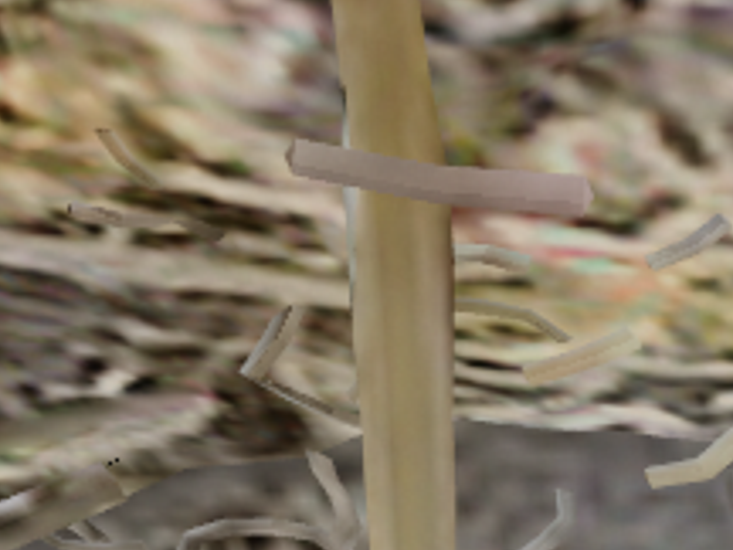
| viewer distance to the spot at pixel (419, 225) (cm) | 15 |
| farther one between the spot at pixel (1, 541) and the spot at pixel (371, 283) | spot at pixel (1, 541) |
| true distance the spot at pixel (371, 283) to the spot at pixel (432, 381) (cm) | 1 |
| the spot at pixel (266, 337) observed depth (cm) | 22 |
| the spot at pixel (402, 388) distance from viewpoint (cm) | 15 |
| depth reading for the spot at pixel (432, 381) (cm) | 15 |
